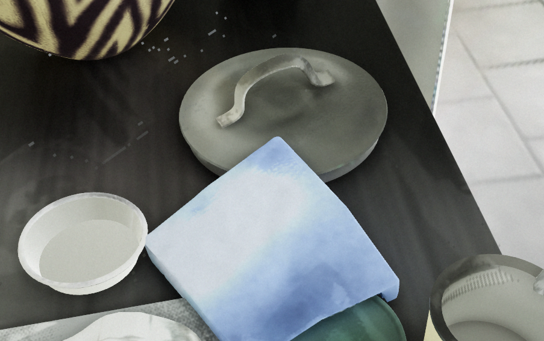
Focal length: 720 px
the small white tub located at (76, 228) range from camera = 57.4cm
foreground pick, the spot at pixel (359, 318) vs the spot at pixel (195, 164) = The spot at pixel (359, 318)
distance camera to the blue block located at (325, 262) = 50.7cm
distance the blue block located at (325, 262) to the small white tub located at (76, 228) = 20.8cm
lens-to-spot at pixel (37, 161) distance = 64.0cm
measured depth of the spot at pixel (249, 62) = 69.7cm
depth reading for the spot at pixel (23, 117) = 68.9cm
